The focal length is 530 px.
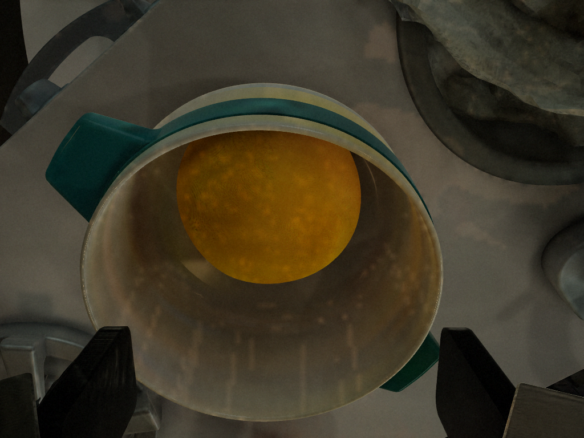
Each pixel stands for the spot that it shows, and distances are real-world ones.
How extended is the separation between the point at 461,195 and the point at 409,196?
108mm

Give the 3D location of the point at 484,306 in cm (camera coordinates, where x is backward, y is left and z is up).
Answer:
(-29.4, -10.6, -4.8)

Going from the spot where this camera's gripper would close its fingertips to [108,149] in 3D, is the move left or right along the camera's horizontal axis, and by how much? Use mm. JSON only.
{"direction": "left", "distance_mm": 56}

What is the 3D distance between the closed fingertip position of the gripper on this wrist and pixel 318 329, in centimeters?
11.7

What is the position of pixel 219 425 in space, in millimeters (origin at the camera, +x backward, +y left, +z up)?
(-335, 46, -129)

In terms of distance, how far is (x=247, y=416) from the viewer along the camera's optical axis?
209mm

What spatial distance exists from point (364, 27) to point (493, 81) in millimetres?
57

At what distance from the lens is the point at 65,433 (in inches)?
3.45

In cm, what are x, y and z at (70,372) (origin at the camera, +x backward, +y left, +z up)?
(-10.1, 4.2, -2.9)

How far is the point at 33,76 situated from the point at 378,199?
9.64 inches

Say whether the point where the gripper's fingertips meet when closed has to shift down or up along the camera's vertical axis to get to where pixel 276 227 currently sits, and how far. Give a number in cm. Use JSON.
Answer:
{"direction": "up", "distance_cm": 2.9}

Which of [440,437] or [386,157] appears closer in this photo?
[386,157]

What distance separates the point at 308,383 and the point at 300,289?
46 mm

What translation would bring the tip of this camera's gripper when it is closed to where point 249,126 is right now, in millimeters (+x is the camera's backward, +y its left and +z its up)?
(-20, 10, 58)

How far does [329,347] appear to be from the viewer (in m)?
0.234

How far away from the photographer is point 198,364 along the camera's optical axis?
0.734ft

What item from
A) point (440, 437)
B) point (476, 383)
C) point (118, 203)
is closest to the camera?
point (476, 383)

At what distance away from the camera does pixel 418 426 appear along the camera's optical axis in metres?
0.339

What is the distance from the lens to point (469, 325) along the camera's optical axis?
0.985ft

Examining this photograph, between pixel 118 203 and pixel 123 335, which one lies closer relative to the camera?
pixel 123 335

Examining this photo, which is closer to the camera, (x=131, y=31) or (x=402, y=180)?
(x=402, y=180)

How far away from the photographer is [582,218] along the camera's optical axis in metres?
0.268

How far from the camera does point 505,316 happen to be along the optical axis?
29.8cm

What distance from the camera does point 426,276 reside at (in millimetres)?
192

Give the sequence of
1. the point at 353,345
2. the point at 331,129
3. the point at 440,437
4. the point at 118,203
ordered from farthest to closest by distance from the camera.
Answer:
the point at 440,437 → the point at 353,345 → the point at 118,203 → the point at 331,129

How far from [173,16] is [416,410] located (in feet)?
0.863

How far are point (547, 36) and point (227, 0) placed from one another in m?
0.126
